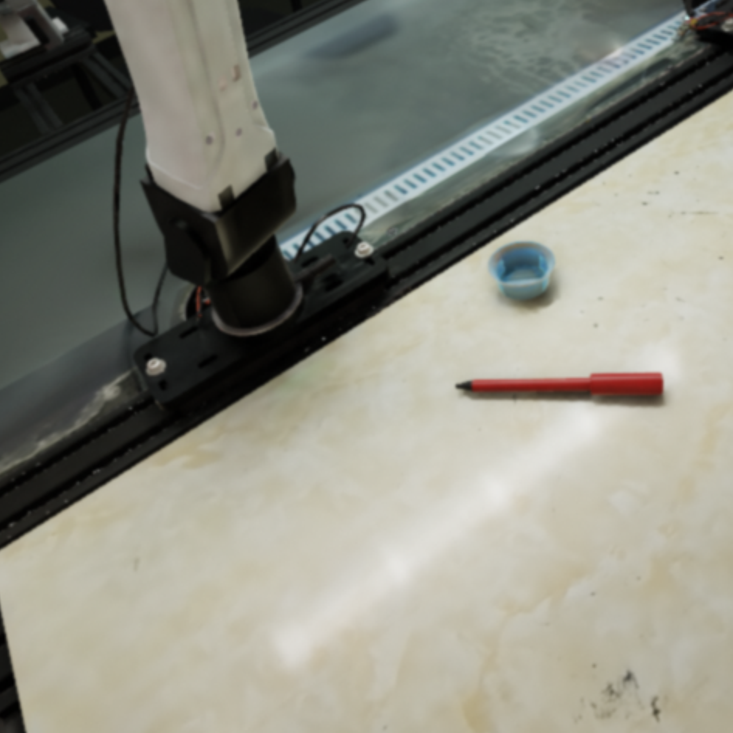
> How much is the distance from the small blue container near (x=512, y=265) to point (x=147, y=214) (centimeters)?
Approximately 38.3 centimeters.
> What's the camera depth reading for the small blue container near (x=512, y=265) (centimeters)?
That's 52.6 centimeters.
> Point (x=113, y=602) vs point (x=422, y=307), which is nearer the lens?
Point (x=113, y=602) is nearer.
